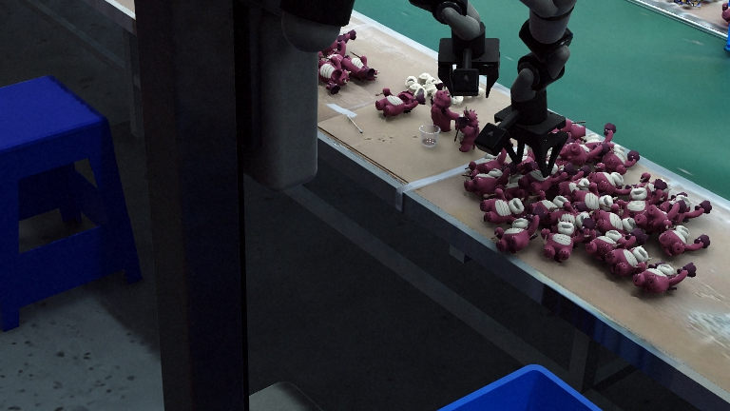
Any idea how far the toy dragon seen at (385, 104) is from the finished dragon seen at (532, 185)?
Answer: 0.41 meters
Range to the stool seen at (39, 159)?
Answer: 2.74 meters
is the camera less than 3 meters away from the spot at pixel (622, 110)
Answer: yes
Tell me the distance from the viewpoint to the toy dragon seen at (385, 104).
Answer: 2.22 meters
Could you estimate how far the finished dragon seen at (532, 185) is from the camera?
Answer: 1.92 meters
